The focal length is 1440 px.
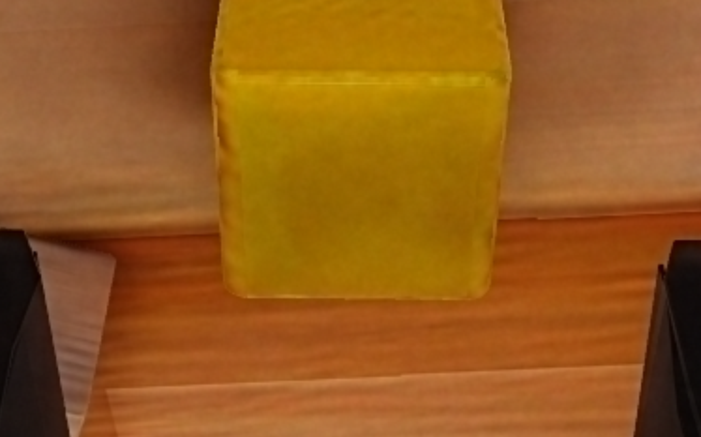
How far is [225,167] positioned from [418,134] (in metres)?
0.020

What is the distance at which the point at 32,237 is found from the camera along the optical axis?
186mm

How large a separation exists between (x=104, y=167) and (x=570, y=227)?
60 mm

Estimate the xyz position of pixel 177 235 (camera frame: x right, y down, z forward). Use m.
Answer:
(-0.023, 0.002, 0.188)

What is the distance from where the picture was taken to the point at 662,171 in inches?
7.10

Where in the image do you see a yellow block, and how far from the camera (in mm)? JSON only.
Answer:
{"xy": [409, 17], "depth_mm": 143}

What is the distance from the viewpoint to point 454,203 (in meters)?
0.145

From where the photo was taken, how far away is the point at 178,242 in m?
0.188

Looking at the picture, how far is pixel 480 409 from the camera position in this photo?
0.209 metres

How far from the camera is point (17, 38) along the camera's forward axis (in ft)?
0.550

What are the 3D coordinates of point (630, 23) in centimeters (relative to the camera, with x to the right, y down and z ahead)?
(3.2, -2.3, 16.6)

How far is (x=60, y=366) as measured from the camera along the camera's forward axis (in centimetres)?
17.2

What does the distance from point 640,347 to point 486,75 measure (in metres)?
0.077

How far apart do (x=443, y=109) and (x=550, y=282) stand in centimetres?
6.1

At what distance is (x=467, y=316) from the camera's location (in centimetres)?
19.7
